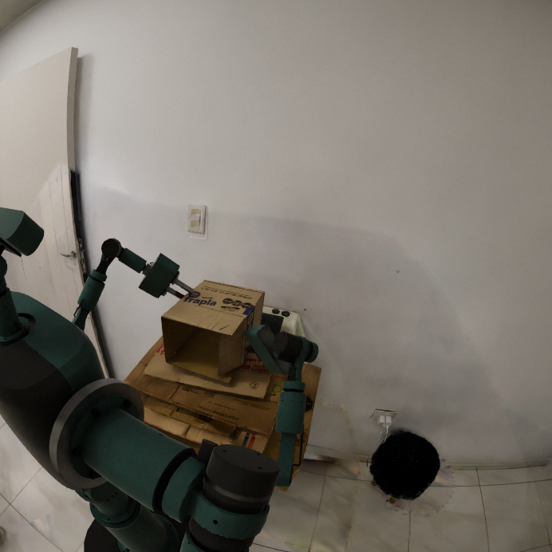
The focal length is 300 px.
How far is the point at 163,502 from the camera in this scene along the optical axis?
8.96 inches

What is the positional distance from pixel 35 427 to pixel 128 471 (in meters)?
0.134

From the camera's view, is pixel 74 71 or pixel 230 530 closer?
pixel 230 530

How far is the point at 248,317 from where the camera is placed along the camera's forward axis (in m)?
0.862

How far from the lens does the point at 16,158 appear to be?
45.14 inches

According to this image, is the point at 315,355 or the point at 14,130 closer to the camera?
the point at 315,355

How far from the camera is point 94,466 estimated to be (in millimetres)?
252

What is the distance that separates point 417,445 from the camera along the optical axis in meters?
1.181

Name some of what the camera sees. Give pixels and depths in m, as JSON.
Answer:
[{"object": "brown cardboard box", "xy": [202, 324], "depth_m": 0.797}, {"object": "black fluffy round stool", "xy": [408, 474], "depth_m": 1.037}]

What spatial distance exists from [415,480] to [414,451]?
0.545 ft

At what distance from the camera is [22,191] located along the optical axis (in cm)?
122.1

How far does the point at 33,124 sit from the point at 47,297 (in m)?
1.042

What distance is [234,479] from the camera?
0.231m

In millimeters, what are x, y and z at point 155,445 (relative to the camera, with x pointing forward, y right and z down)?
(270, -131, 185)

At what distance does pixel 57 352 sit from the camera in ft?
0.977

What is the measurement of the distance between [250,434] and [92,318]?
48.18 inches

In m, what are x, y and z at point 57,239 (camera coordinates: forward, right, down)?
(1.287, -1.162, -0.196)
